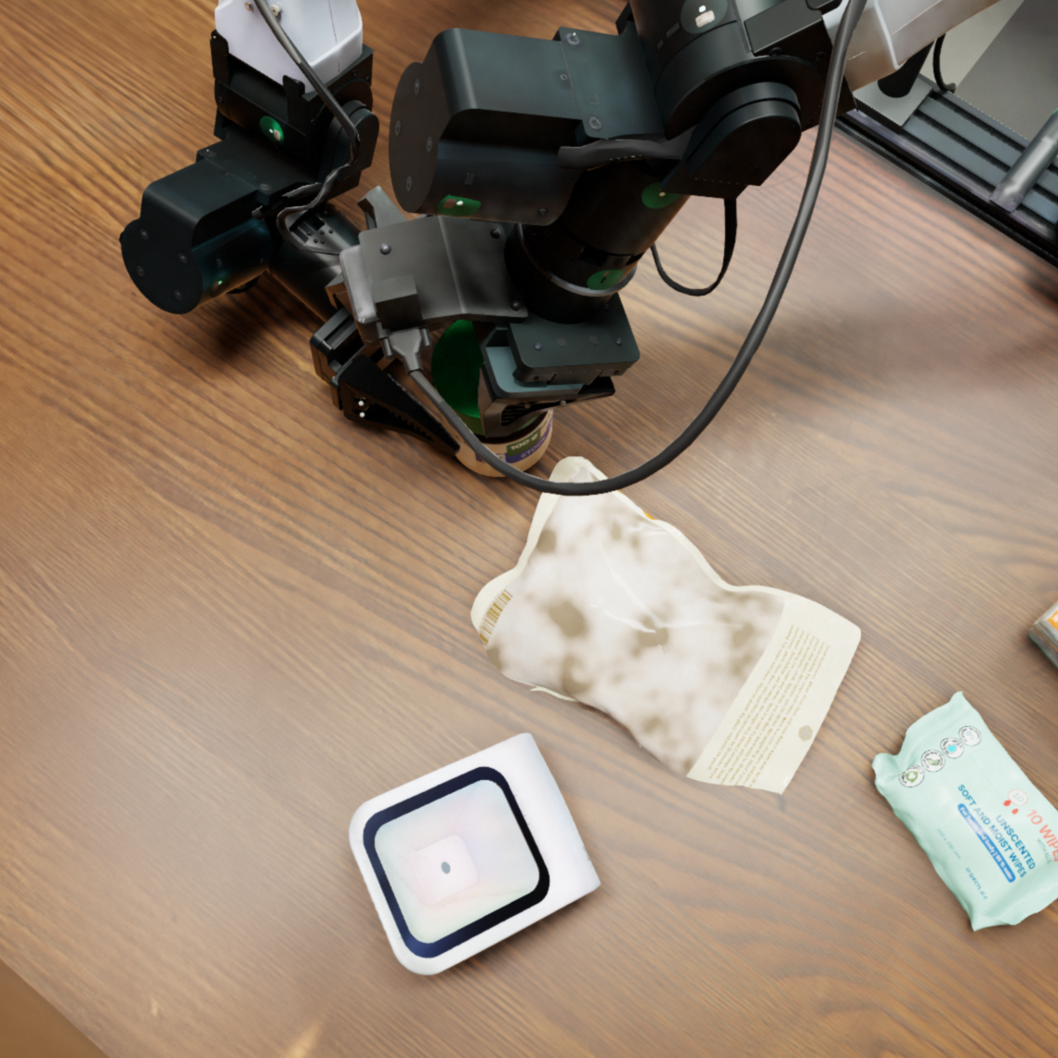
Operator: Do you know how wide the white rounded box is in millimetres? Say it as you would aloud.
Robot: one hundred fifteen millimetres
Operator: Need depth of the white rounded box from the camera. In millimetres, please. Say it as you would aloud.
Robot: five hundred eighty-one millimetres
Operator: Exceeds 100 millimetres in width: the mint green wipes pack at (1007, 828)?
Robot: no
